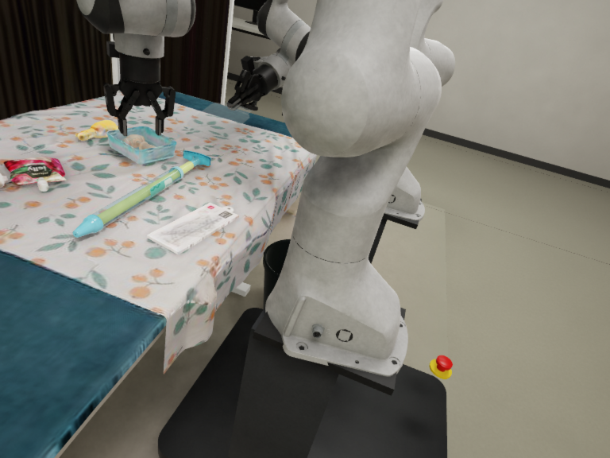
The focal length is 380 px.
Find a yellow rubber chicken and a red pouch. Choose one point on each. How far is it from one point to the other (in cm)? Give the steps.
Yellow rubber chicken: pixel (98, 132), depth ≈ 98.3 cm
Red pouch: pixel (24, 172), depth ≈ 74.9 cm
Gap in the image plane ≈ 14.0 cm
Depth gap = 98.3 − 74.9 = 23.4 cm
Straight-line distance = √(gap in the image plane² + depth gap²) = √(14.0² + 23.4²) = 27.3 cm
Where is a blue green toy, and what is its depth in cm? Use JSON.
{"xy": [114, 212], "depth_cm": 68.6}
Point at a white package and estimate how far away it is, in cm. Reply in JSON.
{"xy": [174, 238], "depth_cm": 68.5}
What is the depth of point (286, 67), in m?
1.130
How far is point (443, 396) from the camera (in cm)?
120.2
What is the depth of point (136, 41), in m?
0.701
